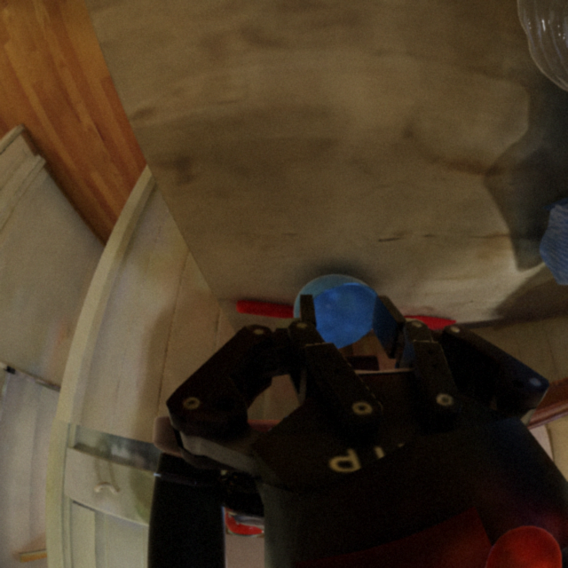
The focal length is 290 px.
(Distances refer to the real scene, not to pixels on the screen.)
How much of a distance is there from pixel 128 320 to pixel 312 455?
504 millimetres

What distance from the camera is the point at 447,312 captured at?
304 mm

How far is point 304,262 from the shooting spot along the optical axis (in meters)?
0.224

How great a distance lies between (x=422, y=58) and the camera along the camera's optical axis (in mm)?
89

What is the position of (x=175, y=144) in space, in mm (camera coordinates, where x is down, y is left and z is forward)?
(-74, 57, 133)

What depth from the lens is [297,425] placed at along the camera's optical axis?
2.91 inches

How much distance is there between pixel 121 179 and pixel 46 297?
0.691 metres

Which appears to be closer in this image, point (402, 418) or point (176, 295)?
point (402, 418)

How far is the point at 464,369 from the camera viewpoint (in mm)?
114

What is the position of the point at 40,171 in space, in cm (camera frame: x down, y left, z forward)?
(-54.0, 117.1, 96.7)

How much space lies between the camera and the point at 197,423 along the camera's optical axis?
7.2cm

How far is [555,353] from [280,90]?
1.999 feet

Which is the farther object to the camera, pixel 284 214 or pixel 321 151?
pixel 284 214

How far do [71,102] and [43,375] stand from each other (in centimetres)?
123.4

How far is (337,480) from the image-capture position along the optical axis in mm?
42

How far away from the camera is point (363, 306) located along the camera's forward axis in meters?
0.247

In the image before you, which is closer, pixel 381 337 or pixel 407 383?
pixel 407 383
